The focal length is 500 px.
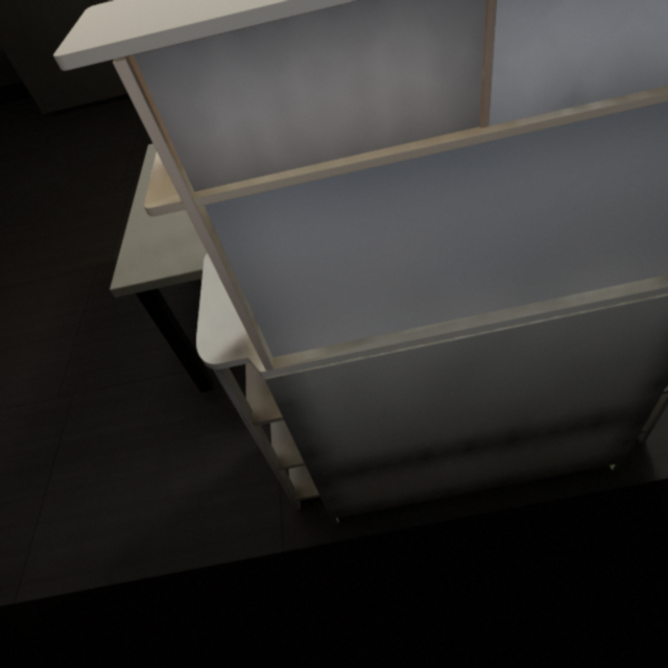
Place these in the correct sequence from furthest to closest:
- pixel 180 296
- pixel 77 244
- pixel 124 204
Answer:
pixel 124 204, pixel 77 244, pixel 180 296

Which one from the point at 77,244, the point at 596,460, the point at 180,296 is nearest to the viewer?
the point at 596,460

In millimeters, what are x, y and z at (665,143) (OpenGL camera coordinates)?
(333, 191, -498)

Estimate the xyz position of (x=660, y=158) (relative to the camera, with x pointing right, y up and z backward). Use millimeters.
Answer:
(336, 181, -510)

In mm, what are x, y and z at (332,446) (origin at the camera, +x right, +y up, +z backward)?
(-3, -184, -813)

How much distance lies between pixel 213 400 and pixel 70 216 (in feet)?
4.32

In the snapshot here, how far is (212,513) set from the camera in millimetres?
1132

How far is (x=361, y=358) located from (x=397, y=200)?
22.5cm

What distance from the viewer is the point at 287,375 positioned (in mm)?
661

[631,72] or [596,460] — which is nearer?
[631,72]

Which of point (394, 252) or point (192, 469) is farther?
point (192, 469)

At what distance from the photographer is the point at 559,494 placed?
1027 millimetres

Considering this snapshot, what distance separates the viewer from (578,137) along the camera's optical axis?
481 mm

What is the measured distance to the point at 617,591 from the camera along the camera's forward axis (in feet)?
2.93

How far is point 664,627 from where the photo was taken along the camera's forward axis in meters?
0.85

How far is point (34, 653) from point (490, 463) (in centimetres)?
98.1

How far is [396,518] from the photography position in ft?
3.46

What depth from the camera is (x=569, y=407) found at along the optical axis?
32.15 inches

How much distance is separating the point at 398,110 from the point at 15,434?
1426 mm

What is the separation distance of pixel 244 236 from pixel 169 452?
35.46 inches

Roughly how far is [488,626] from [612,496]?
363mm

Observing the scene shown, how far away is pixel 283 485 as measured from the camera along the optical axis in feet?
3.31

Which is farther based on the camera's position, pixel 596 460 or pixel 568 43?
pixel 596 460
